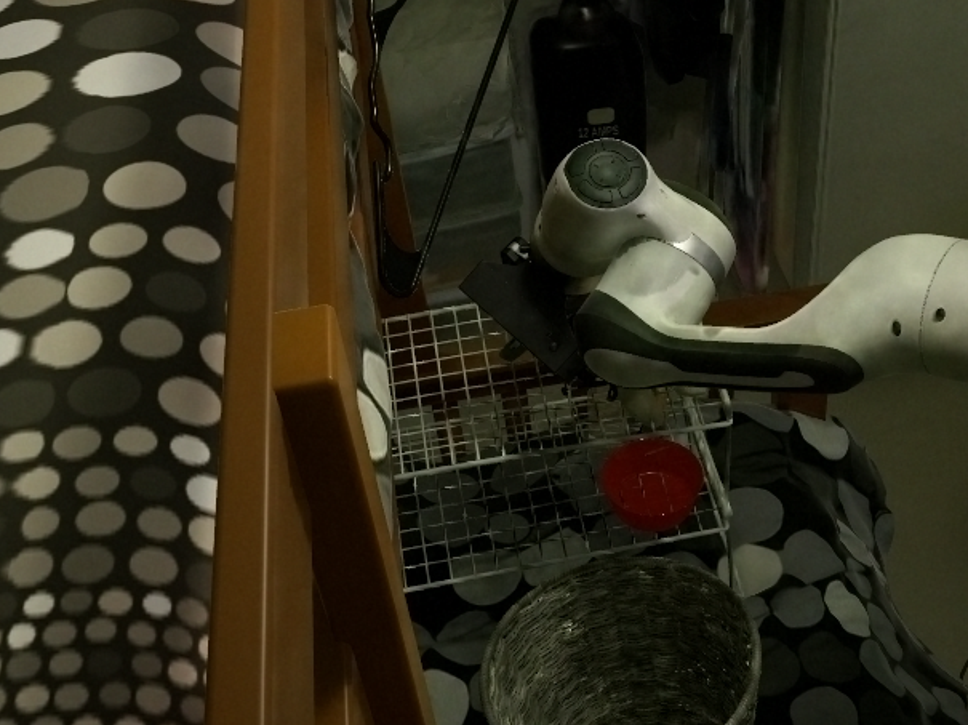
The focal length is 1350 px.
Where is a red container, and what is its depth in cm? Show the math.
Location: (648, 468)
Endpoints: (602, 484), (702, 484)
Size in pixels = 702 − 602 = 100 px
True size ≈ 11.7 cm
Depth = focal length × true size / size in pixels = 1350 × 11.7 / 100 = 157.9 cm
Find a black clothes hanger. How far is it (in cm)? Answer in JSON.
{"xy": [399, 266], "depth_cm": 113.3}
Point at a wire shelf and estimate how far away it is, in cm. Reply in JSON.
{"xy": [724, 400], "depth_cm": 146.3}
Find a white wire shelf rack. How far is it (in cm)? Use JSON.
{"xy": [711, 476], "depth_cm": 160.7}
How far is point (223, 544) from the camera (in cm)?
43.7
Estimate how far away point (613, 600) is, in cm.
144.8
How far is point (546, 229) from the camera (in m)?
1.215
